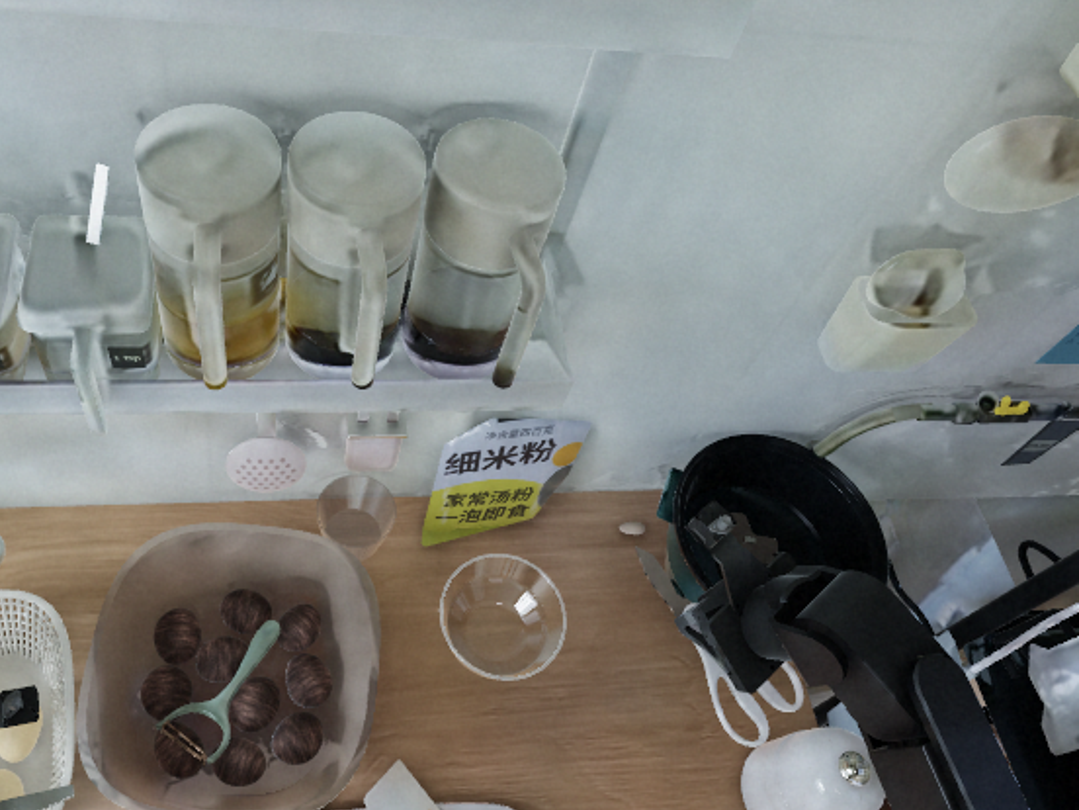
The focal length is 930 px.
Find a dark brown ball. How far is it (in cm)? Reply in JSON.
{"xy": [307, 685], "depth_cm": 83.9}
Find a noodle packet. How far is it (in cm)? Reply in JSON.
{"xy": [530, 454], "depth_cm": 91.1}
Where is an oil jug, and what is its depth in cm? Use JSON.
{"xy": [483, 259], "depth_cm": 54.0}
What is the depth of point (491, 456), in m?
0.907
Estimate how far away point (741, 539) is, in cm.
98.4
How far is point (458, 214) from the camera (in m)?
0.520
